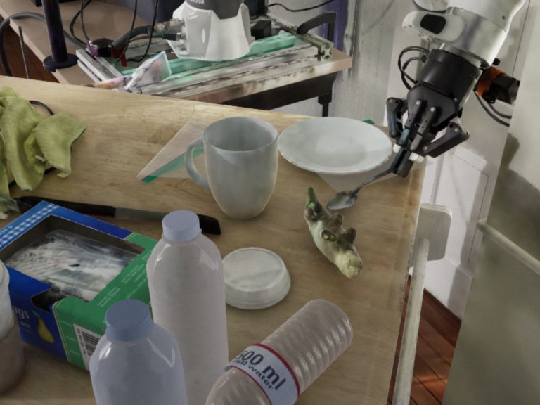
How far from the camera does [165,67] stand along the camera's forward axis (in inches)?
50.43

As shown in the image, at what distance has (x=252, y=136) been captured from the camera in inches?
33.01

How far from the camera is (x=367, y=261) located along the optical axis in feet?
2.496

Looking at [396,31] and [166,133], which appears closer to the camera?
[166,133]

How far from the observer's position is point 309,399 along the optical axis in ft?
1.956

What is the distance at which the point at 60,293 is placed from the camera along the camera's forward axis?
2.053 feet

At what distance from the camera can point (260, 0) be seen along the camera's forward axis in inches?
63.04

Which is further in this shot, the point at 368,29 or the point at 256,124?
the point at 368,29

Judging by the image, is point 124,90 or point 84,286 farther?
point 124,90

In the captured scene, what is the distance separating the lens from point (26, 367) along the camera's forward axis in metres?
0.627

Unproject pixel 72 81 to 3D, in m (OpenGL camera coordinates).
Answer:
(-0.426, 0.261, -1.358)

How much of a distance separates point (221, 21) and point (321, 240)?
71.5 centimetres

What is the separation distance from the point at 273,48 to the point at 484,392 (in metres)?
0.860

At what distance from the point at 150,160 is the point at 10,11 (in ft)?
3.406

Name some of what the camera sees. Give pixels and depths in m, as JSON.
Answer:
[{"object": "white cup lid", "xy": [257, 285], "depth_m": 0.696}, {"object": "silver spoon", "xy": [344, 200], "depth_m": 0.841}, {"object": "white dish", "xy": [328, 138], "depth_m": 0.994}, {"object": "white mug", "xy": [253, 159], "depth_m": 0.761}, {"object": "water bottle", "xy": [154, 367], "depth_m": 0.412}]

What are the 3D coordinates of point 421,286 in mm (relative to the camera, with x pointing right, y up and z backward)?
(215, -119, -898)

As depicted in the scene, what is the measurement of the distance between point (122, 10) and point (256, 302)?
128.7 centimetres

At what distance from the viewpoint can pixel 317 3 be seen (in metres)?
2.156
